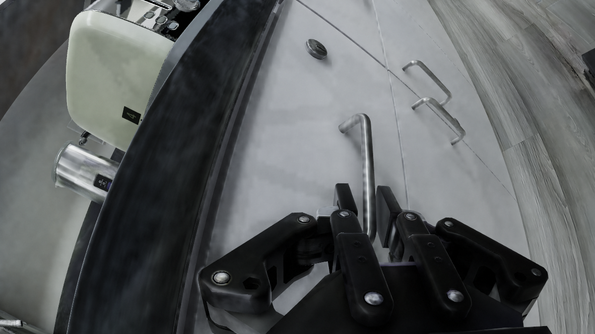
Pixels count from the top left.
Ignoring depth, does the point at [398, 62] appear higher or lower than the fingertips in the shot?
higher
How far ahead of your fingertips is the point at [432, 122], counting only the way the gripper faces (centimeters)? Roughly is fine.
22
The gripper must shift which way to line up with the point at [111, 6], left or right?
left
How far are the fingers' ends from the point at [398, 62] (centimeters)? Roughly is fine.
30
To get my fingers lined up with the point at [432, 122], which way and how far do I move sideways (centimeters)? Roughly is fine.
14 right
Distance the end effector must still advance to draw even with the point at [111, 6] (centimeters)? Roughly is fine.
13
